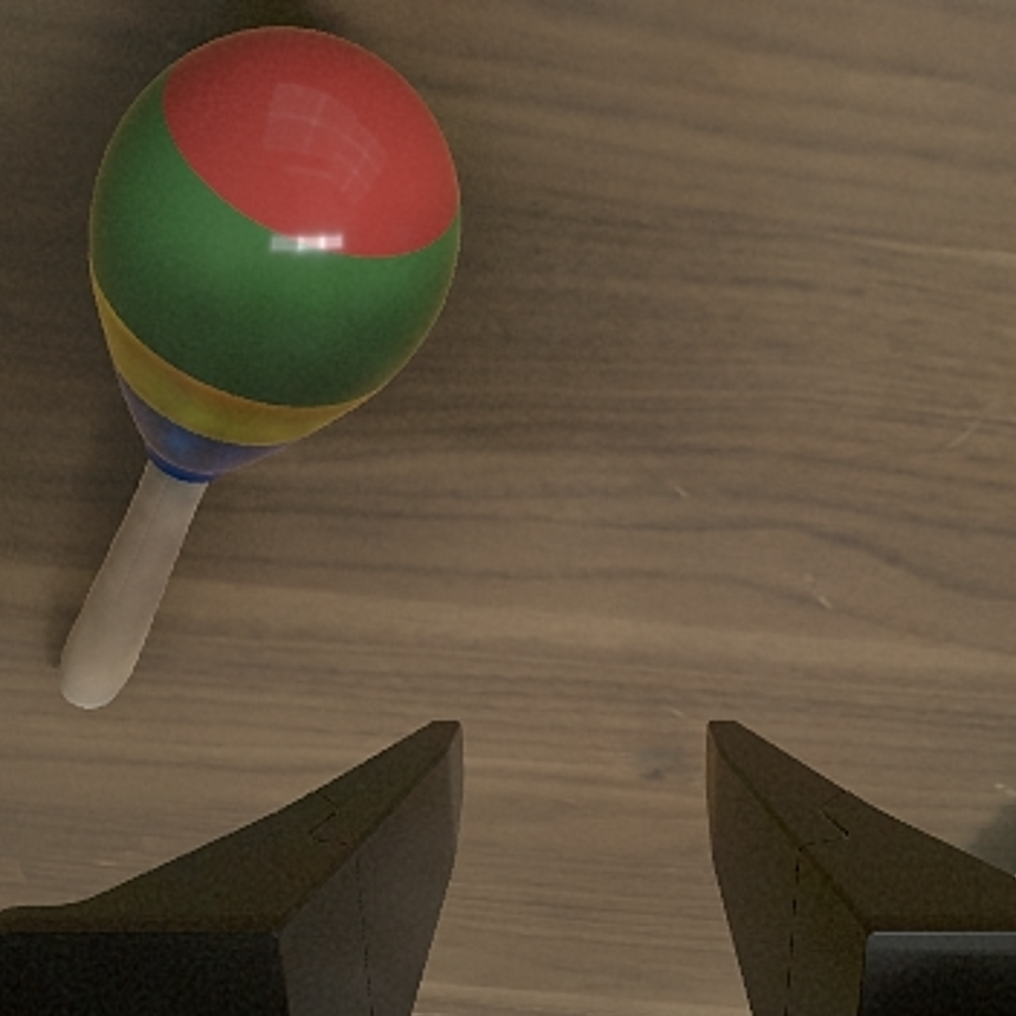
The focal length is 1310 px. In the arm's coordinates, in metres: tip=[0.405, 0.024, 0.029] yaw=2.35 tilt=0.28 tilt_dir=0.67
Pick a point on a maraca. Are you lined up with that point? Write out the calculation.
Maraca: at (290, 218)
Spot straight below the gripper: (606, 342)
Offset right in the image ≈ -0.043 m
Offset up in the image ≈ 0.055 m
Image right, in the arm's axes = (cos(yaw), sin(yaw)) = (cos(2.35), sin(2.35)) = (-0.703, 0.711)
Image up, in the arm's axes = (-sin(yaw), cos(yaw)) = (-0.711, -0.703)
Move = offset right × image right + offset up × image up = -0.043 × (-0.703, 0.711) + 0.055 × (-0.711, -0.703) = (-0.009, -0.069) m
Goal = tip + move = (0.405, 0.024) + (-0.009, -0.069) = (0.396, -0.045) m
Length of the move = √((-0.009)² + (-0.069)²) = 0.070 m
Lined up (within 0.02 m)? 0.070 ≥ 0.02, so no
